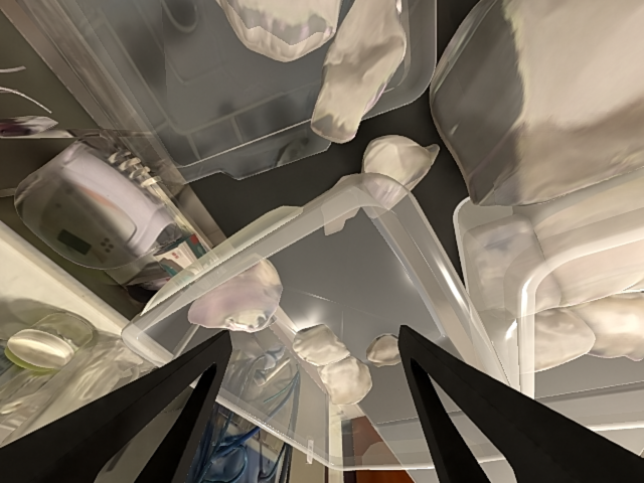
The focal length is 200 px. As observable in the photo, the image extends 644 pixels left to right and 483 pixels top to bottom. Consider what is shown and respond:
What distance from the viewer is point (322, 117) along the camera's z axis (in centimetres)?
17.4

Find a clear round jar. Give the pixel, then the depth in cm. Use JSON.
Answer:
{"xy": [69, 333], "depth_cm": 35.7}

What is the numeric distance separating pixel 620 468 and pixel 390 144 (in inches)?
7.32

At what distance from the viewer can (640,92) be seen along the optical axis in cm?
12.2

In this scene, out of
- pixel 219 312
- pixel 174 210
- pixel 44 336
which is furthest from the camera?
pixel 174 210

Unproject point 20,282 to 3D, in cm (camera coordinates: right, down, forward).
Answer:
(-51.5, 7.0, 33.8)

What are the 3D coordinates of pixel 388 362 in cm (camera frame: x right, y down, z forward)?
(11.5, 20.8, 34.0)

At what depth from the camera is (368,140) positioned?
8.38 inches

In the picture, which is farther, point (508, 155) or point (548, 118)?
point (508, 155)

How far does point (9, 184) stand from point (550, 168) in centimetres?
118.0

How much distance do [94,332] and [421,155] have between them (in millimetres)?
640

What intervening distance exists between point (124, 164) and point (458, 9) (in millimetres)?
674

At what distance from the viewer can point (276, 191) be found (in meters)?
0.242

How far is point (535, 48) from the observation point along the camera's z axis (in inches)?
4.55

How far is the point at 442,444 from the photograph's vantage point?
0.071 metres

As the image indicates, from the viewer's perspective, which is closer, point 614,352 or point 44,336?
point 614,352

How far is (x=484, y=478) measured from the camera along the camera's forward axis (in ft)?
0.213

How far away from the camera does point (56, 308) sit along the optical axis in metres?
0.366
